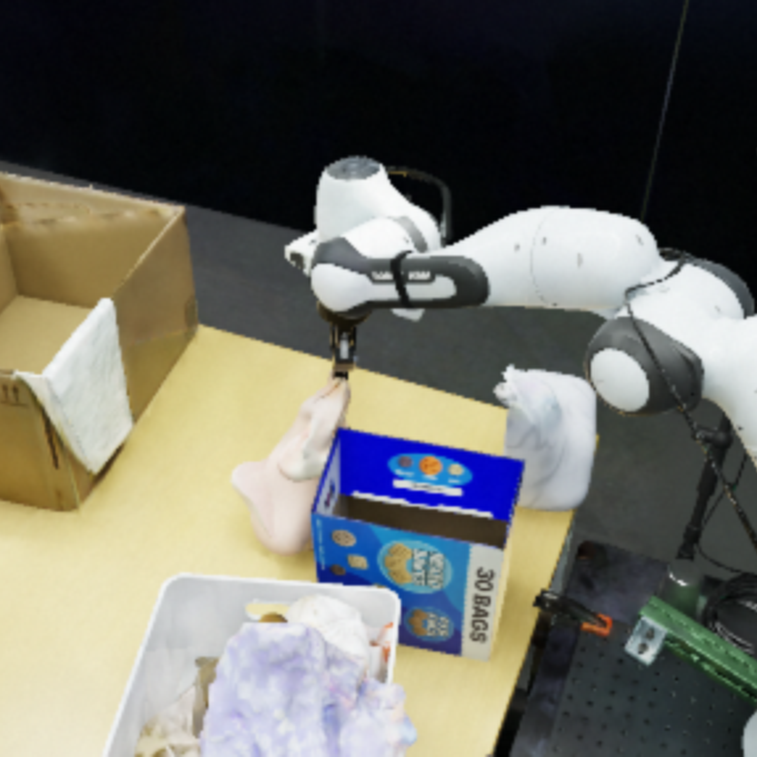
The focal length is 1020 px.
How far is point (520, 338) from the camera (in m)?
3.125
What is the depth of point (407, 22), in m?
2.932
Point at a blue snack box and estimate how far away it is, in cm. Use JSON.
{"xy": [452, 557], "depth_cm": 126.7}
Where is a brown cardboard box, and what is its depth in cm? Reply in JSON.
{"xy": [11, 296], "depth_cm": 188.7}
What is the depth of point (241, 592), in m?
1.269
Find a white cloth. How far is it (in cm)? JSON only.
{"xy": [106, 410], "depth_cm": 153.2}
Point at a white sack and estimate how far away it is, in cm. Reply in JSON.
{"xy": [539, 418], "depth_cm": 148.8}
